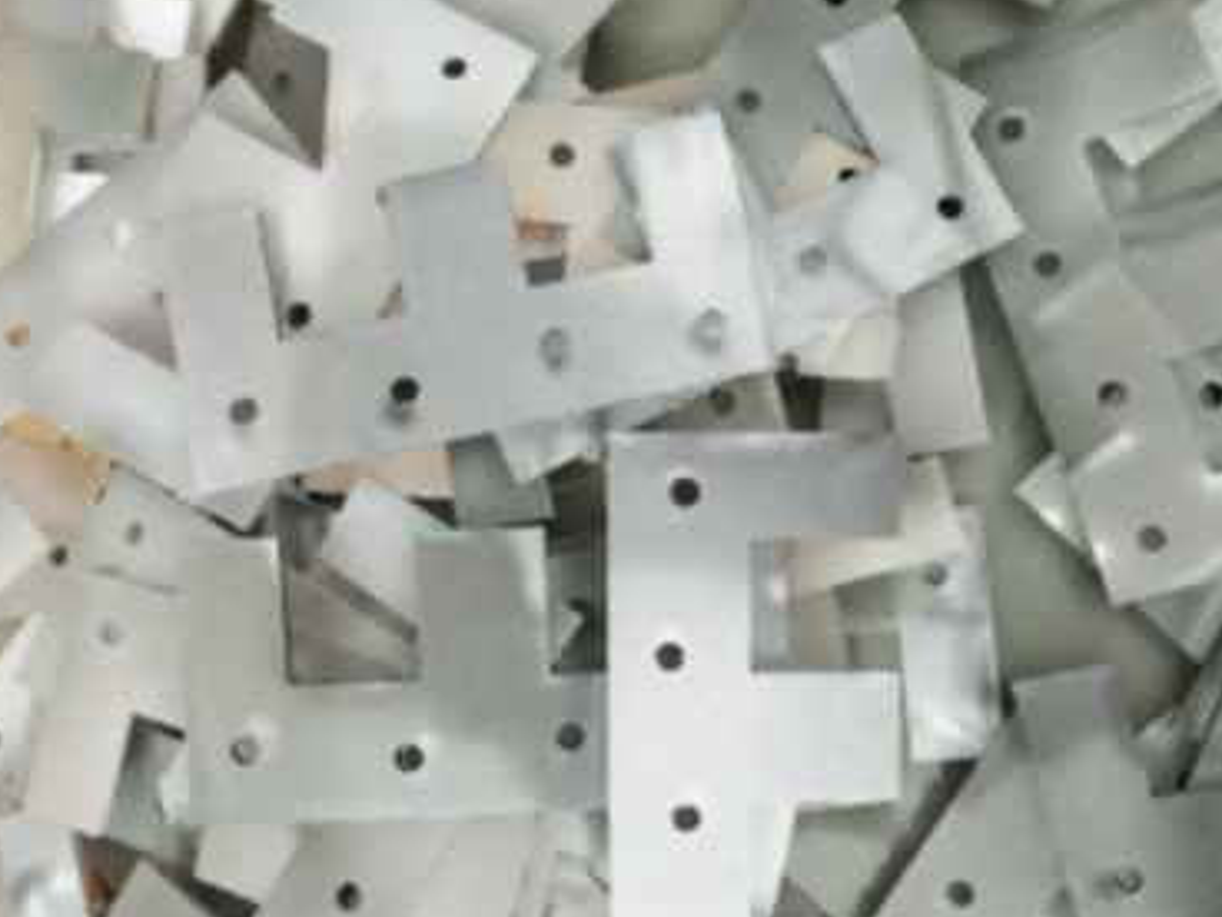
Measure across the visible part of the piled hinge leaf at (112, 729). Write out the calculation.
Actual size ≈ 4.9 cm
Edges: (86, 833), (150, 584)
Apparent size = √((150 − 86)² + (833 − 584)²) = 257 px
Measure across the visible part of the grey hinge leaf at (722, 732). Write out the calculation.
Actual size ≈ 4.9 cm
Edges: (607, 732), (899, 732)
Apparent size = 899 − 607 = 292 px
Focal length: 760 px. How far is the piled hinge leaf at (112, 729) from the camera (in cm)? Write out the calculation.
Depth = focal length × actual size ÷ apparent size = 760 × 4.9 ÷ 257 = 14.5 cm
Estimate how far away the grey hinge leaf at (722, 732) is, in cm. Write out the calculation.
Depth = focal length × actual size ÷ apparent size = 760 × 4.9 ÷ 292 = 12.8 cm
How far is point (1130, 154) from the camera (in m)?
0.146
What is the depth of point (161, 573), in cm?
14.9
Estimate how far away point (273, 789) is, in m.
0.129
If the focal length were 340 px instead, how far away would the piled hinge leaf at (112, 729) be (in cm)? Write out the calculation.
Depth = focal length × actual size ÷ apparent size = 340 × 4.9 ÷ 257 = 6.5 cm
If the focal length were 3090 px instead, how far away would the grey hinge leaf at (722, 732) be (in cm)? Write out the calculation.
Depth = focal length × actual size ÷ apparent size = 3090 × 4.9 ÷ 292 = 51.9 cm
